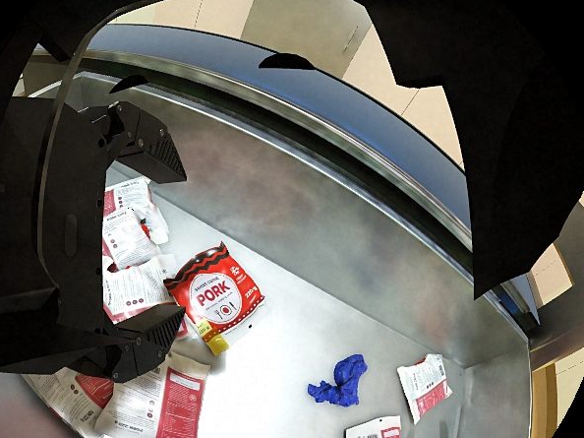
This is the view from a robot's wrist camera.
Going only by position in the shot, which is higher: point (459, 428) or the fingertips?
the fingertips
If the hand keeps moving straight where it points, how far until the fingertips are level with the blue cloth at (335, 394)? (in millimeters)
149 millimeters
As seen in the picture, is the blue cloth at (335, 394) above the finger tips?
no
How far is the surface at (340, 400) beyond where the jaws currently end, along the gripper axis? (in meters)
0.148 meters
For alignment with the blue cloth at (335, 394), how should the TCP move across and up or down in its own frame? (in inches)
right by 7.4 inches, down by 10.1 inches
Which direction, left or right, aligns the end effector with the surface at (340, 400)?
right
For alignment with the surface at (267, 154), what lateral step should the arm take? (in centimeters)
right by 7.2 centimeters
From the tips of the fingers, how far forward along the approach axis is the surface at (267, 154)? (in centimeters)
10.4 centimeters
